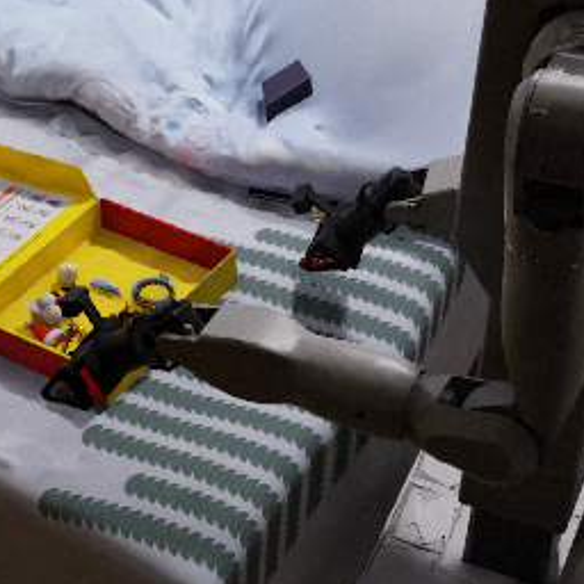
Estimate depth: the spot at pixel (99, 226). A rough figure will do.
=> 3.0 m
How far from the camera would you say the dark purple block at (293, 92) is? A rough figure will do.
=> 3.1 m
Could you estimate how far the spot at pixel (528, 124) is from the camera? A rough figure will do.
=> 2.0 m
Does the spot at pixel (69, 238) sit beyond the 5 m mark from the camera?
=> no
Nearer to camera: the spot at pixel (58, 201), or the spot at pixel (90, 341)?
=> the spot at pixel (90, 341)
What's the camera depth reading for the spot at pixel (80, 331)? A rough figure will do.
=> 2.8 m
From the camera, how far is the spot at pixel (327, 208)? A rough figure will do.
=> 2.8 m
